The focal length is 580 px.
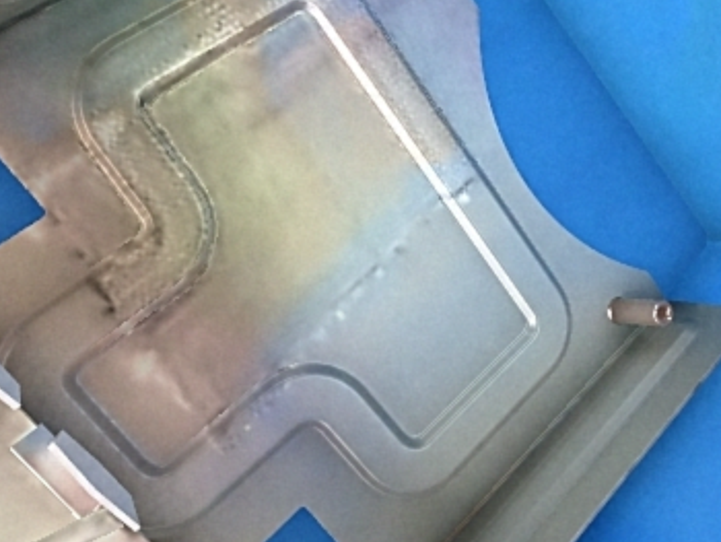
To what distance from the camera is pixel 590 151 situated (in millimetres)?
118

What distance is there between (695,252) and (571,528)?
7.2cm

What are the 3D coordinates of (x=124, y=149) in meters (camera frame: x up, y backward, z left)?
(0.018, -0.091, 0.035)

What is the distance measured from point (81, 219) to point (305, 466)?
0.171 ft

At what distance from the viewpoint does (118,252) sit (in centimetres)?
9.1

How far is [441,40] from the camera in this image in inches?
4.25

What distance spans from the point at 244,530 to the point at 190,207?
0.169 feet

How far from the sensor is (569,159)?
11.7cm

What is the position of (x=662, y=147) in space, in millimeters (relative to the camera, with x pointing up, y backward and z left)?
(27, -120, -66)

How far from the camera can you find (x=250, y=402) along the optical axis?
0.096 metres

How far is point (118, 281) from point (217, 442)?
29mm

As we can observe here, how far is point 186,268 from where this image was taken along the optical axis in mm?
93

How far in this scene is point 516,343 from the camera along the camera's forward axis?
0.111 metres

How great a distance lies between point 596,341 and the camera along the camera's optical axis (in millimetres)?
117

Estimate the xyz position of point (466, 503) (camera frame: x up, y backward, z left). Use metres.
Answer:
(-0.043, -0.108, -0.020)

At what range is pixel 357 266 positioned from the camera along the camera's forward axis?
10.2 cm
